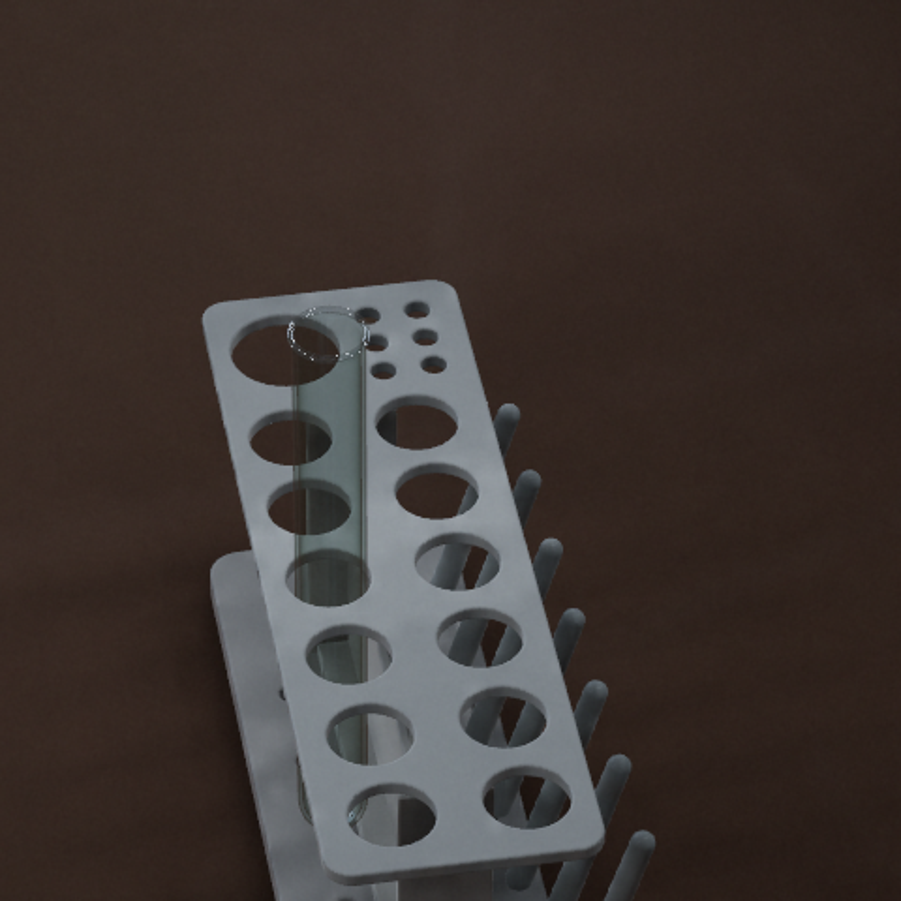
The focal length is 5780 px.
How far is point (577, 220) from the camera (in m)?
1.73
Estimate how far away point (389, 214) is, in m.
1.73
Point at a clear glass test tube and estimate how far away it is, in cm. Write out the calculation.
Pixel: (342, 528)
Edge pixels: (292, 457), (366, 457)
Apparent size = 366 - 292 = 74 px
Real size: about 1.8 cm
Depth = focal length * real size / apparent size = 5780 * 1.8 / 74 = 140.6 cm
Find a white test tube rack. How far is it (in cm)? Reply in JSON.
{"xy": [451, 774], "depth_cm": 140.9}
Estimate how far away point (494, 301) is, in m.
1.70
